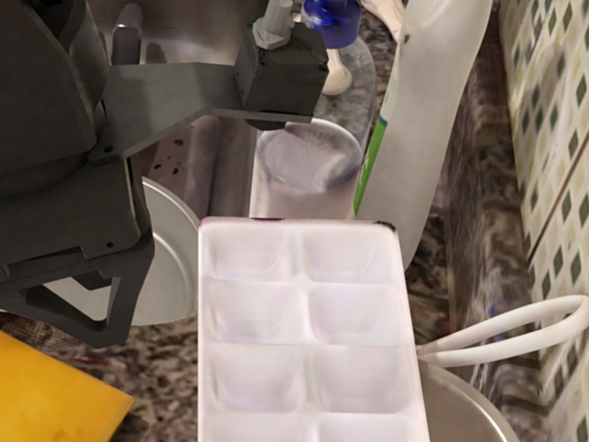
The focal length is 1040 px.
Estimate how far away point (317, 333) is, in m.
0.473
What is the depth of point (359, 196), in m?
0.605
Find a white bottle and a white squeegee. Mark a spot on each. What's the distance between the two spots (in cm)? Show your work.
White bottle: at (404, 181), depth ≈ 57.5 cm
White squeegee: at (567, 329), depth ≈ 44.4 cm
Gap across the image ≈ 9.2 cm
Depth gap = 57.5 - 44.4 = 13.1 cm
Total distance = √(gap across the image² + depth gap²) = √(9.2² + 13.1²) = 16.0 cm
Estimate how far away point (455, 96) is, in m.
0.537
